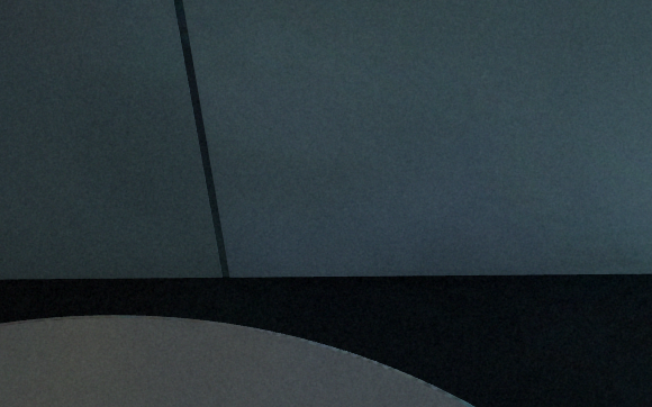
**Question:** i need the depth for the point at <51, 396>
(Unit: inches) No need to be exact. Leave out the unit.
**Answer:** 37

**Question:** At what distance from the camera does the point at <281, 400> appear in inches? No need to be exact. Leave out the unit.
**Answer:** 36

**Question:** how far apart the point at <281, 400> and the point at <123, 346>
(Unit: inches) No need to be exact. Leave out the unit.
**Answer:** 5

**Question:** Distance of the point at <123, 346> from the lens in inches? No need to be exact. Leave out the unit.
**Answer:** 38

**Question:** Estimate the camera's range to the point at <0, 354>. (Unit: inches) No need to be exact. Leave out the unit.
**Answer:** 38

**Question:** Can you tell how far the point at <85, 337> is from the camera in inches? No need to be exact. Leave out the unit.
**Answer:** 38

**Question:** how far is the point at <85, 337> from the point at <359, 403> in real life
(Unit: inches) No need to be exact. Leave out the unit.
**Answer:** 8

